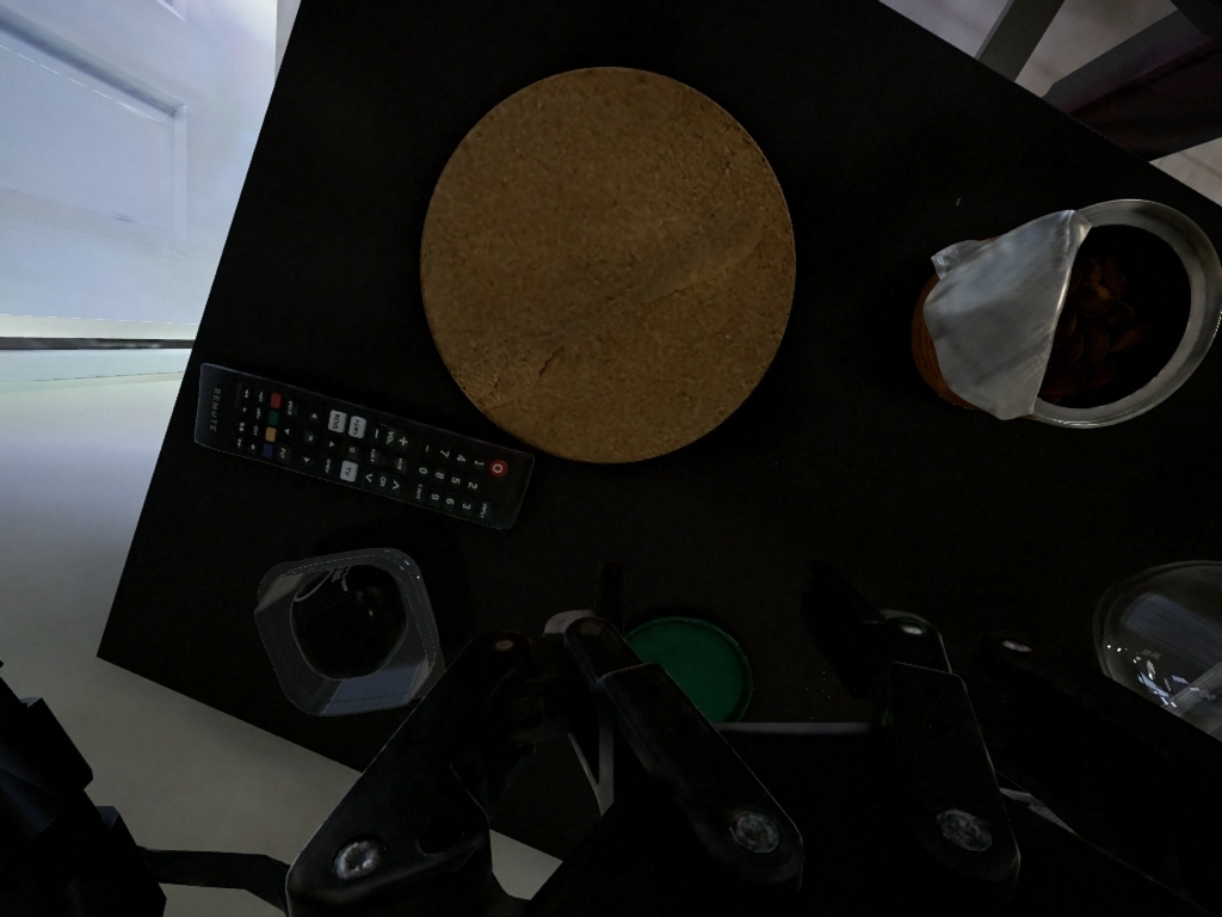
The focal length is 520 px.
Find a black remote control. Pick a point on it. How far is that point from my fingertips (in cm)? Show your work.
Where the fingertips would meet: at (710, 584), depth ≈ 16.6 cm
Black remote control: at (450, 466), depth ≈ 26.5 cm
Forward = object depth - fingertip depth = 26.5 - 16.6 = 9.9 cm
Right of the fingertips ≈ -11.4 cm
Down from the fingertips ≈ -3.6 cm
Straight-line distance = √(forward² + right² + down²) = √(9.9² + (-11.4)² + (-3.6)²) = 15.5 cm
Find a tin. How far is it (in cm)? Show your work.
Position in the image: (1010, 287)
Edges: (1045, 216), (1091, 428)
Size in the image = √((1091 - 1045)² + (428 - 216)²) = 217 px
Actual size ≈ 8.8 cm
Depth = focal length · actual size / size in the image = 520 · 8.8 / 217 = 21.1 cm
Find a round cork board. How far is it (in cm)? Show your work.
Position in the image: (574, 192)
Edges: (608, 66), (608, 462)
Size in the image = 462 - 66 = 396 px
Actual size ≈ 18.3 cm
Depth = focal length · actual size / size in the image = 520 · 18.3 / 396 = 24.0 cm
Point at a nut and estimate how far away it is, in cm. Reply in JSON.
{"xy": [1091, 299], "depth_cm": 22.0}
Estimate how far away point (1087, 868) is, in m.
0.065
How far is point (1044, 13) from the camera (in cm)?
76.1
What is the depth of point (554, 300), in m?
0.256
